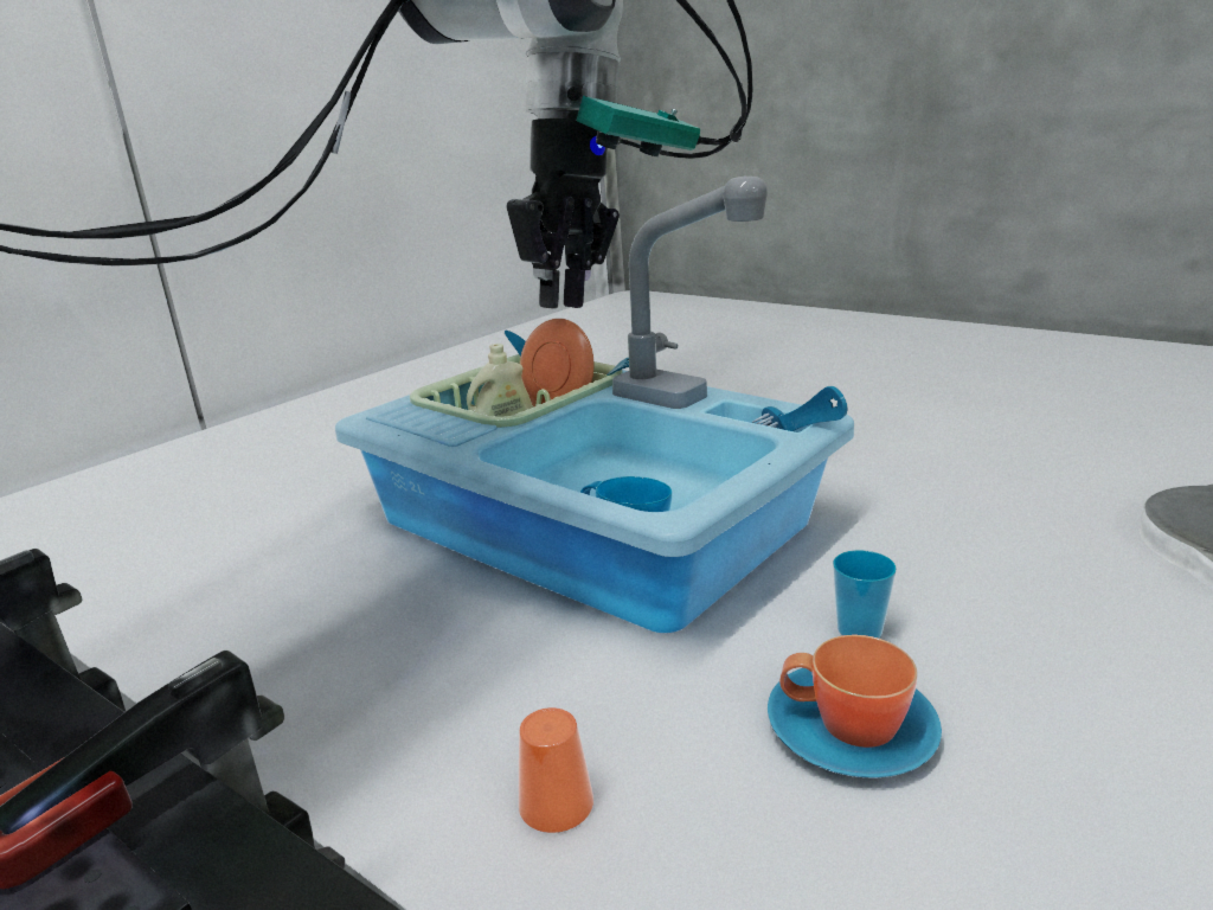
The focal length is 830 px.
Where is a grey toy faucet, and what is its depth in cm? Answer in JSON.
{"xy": [736, 197], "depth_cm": 64.3}
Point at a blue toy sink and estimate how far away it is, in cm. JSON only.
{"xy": [660, 442], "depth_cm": 75.3}
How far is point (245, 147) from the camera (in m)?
1.039
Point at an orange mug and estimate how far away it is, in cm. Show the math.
Location: (857, 709)
Endpoints: (825, 727), (871, 636)
Size in pixels = sqrt((871 - 825)**2 + (727 - 636)**2) = 102 px
Actual size ~ 6.2 cm
Depth = focal length * actual size / size in pixels = 830 * 6.2 / 102 = 50.5 cm
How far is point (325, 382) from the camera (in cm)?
119.9
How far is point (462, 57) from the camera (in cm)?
127.7
